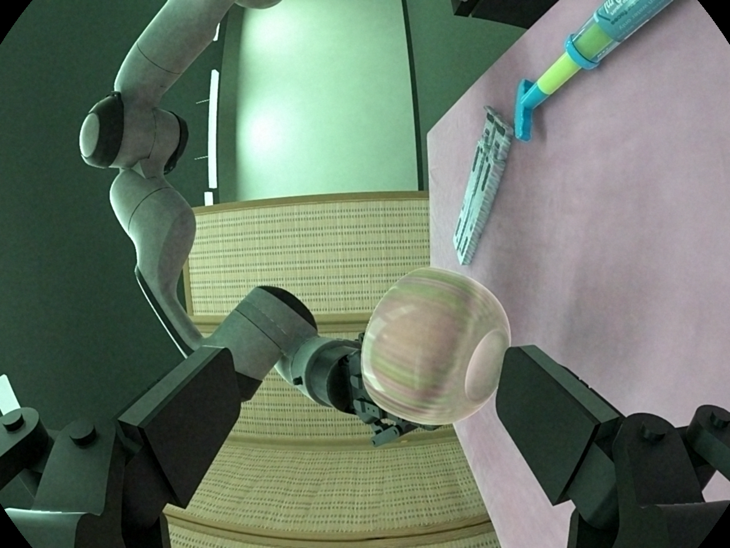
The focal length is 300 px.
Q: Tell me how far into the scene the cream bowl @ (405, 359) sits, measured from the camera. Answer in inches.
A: ~6.5 inches
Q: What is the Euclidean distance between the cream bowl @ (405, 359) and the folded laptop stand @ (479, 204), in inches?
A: ~12.8 inches
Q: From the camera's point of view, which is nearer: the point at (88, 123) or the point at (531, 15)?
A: The point at (88, 123)
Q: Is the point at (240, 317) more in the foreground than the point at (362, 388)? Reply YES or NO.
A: NO
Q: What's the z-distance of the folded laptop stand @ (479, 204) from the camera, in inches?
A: ~16.2 inches
